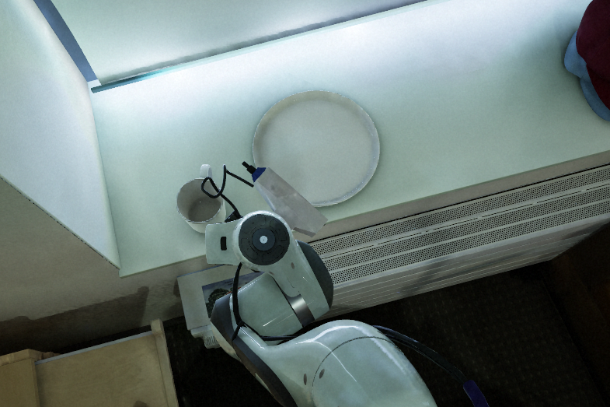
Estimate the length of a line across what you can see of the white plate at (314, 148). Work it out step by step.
Real size ~ 26.3 cm
Opposite edges: (268, 110), (370, 178)
Size in pixels = sqrt((370 - 268)**2 + (178 - 110)**2) = 123 px
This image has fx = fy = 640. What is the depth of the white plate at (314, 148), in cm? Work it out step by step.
Depth = focal length * real size / size in pixels = 640 * 26.3 / 123 = 136.8 cm
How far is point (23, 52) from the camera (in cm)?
102.0
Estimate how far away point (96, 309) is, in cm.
156.2
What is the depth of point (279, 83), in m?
1.413
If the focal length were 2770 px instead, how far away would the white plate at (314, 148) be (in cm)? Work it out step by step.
Depth = focal length * real size / size in pixels = 2770 * 26.3 / 123 = 592.3 cm
